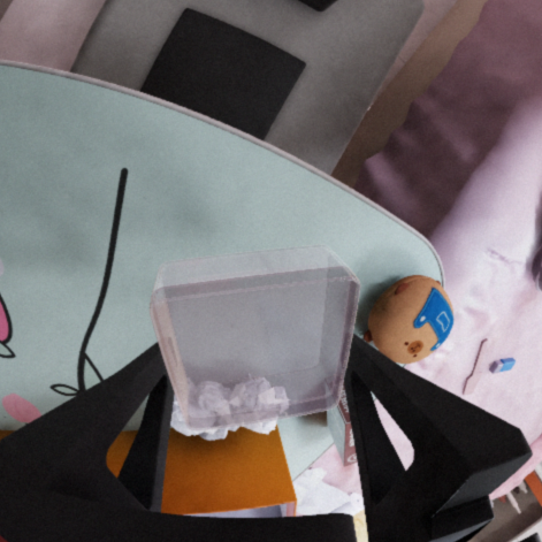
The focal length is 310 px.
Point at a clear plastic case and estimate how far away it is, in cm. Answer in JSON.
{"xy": [288, 302], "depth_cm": 9.1}
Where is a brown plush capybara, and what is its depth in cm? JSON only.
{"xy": [419, 320], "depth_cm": 15.0}
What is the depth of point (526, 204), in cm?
24.8
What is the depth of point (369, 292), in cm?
17.4
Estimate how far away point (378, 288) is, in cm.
17.3
